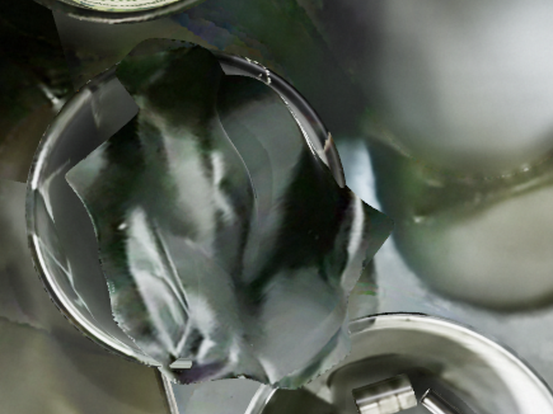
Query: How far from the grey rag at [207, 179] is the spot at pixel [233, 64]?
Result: 0.084 m
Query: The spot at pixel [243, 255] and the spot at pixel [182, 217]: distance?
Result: 0.047 m
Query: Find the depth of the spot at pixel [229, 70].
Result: 0.694 m
